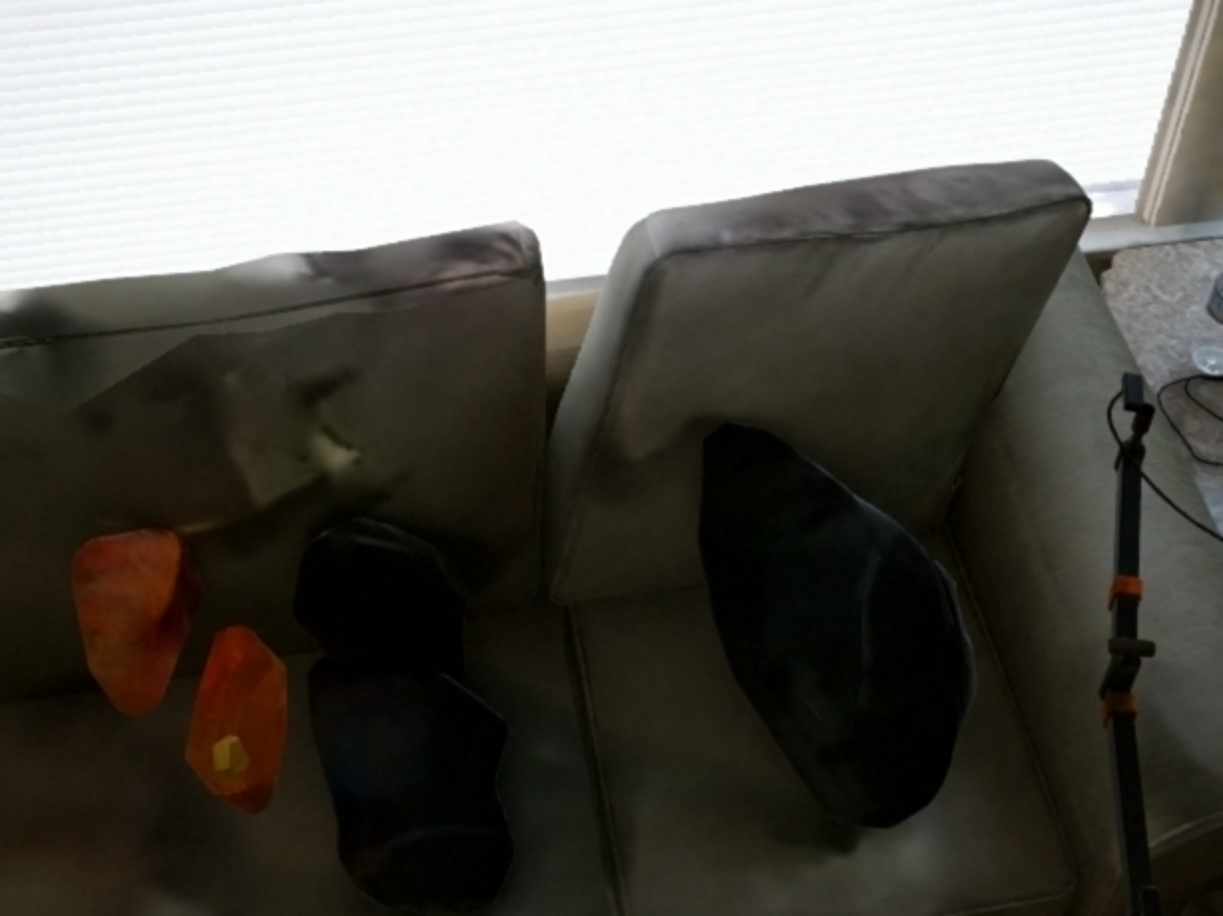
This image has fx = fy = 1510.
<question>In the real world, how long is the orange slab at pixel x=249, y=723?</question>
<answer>around 0.6 ft</answer>
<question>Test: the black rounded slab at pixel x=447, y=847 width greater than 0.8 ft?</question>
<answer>no</answer>
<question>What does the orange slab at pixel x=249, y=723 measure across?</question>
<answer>Somewhere near 0.3 ft.</answer>
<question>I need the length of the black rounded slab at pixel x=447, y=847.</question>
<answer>Looks like 0.9 ft.</answer>
